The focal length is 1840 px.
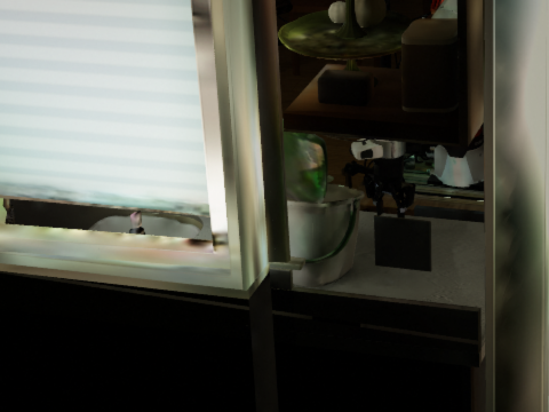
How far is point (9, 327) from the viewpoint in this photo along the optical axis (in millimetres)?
4480

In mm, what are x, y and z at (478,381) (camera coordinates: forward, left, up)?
(4152, -459, -395)

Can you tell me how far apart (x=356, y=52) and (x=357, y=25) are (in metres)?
0.11

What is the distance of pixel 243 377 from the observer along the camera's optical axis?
4310mm

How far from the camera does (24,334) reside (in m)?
4.47

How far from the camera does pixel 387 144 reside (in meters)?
4.43

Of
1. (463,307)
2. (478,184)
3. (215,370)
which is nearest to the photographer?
(463,307)

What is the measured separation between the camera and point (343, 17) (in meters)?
4.10

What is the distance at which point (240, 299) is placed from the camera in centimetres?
418.5

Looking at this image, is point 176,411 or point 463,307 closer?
point 463,307

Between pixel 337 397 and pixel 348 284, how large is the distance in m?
0.28

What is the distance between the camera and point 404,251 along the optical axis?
13.092 feet

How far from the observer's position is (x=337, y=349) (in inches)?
163.53

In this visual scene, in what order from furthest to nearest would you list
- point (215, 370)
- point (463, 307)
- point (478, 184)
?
point (478, 184) → point (215, 370) → point (463, 307)

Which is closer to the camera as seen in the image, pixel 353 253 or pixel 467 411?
pixel 467 411

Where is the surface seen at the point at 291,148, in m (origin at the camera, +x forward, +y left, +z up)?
(4.162, -0.037, 0.130)

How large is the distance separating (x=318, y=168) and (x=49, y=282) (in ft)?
2.32

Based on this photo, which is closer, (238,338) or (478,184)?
(238,338)

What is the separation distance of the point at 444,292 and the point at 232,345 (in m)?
0.51

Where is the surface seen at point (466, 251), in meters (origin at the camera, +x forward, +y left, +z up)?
(4.492, -0.466, -0.110)

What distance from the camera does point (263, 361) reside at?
414.3 cm

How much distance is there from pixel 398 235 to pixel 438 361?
31.2 centimetres

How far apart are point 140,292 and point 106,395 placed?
0.33 metres
